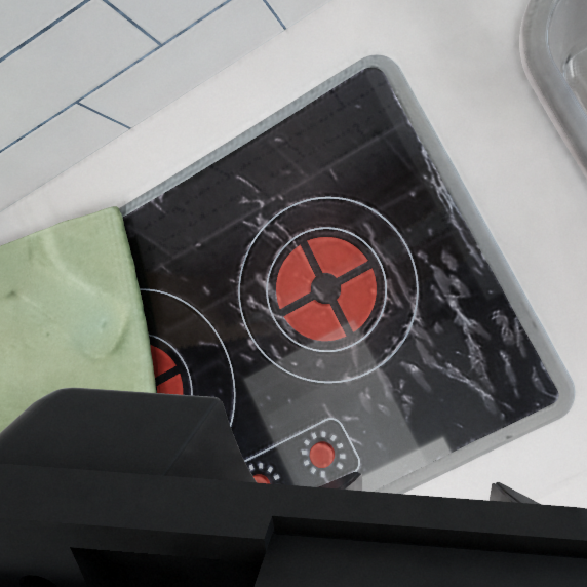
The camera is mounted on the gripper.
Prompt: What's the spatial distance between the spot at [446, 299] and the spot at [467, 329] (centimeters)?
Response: 1.7 cm

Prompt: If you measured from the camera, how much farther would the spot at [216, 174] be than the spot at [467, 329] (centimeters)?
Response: 5.2 cm

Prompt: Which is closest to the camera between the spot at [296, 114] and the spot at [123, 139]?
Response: the spot at [296, 114]

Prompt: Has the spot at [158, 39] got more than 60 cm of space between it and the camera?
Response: no

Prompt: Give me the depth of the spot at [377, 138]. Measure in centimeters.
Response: 23.2 cm

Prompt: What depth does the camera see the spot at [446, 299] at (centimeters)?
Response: 21.8 cm

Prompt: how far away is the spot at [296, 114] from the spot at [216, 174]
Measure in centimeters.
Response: 5.2 cm

